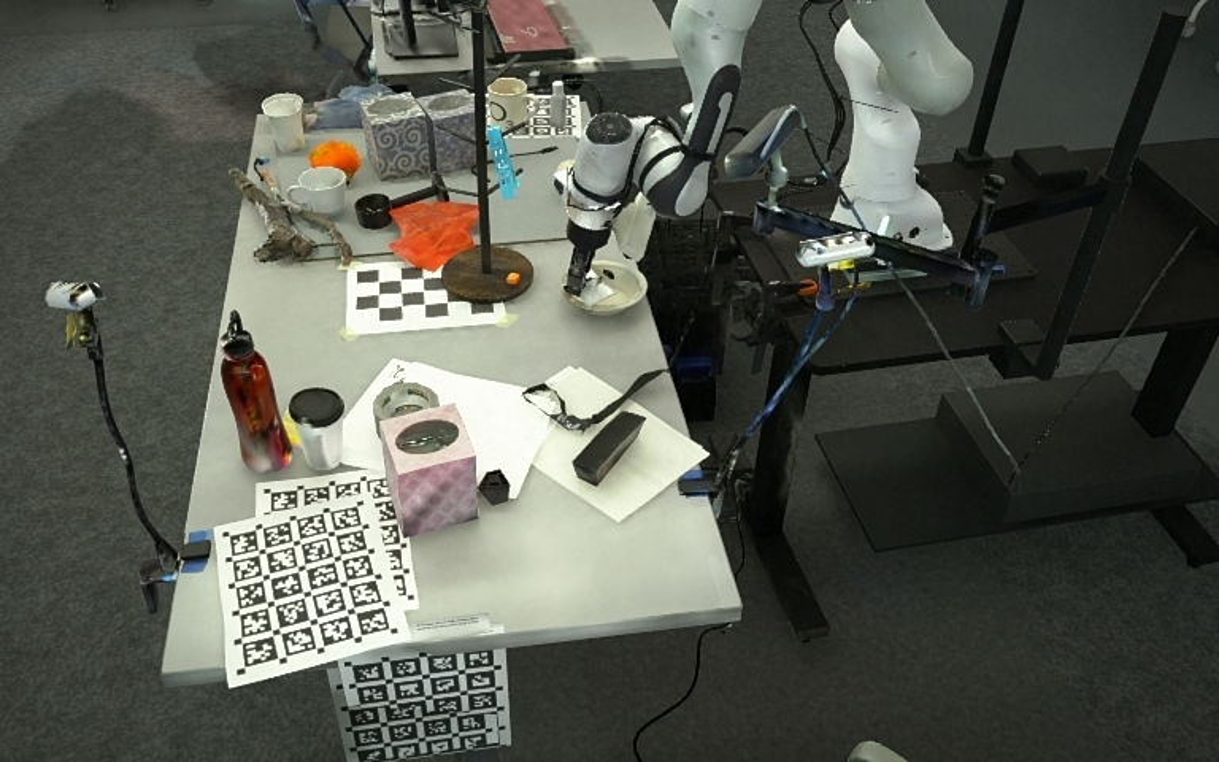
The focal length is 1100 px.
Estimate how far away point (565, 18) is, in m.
2.98
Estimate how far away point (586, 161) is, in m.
1.68
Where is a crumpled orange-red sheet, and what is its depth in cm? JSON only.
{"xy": [437, 227], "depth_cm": 210.8}
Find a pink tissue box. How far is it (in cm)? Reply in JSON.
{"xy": [424, 500], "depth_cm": 152.2}
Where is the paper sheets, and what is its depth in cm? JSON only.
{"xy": [665, 448], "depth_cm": 170.7}
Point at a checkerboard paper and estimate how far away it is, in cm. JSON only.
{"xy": [415, 300], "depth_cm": 198.2}
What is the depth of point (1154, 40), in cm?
142.7
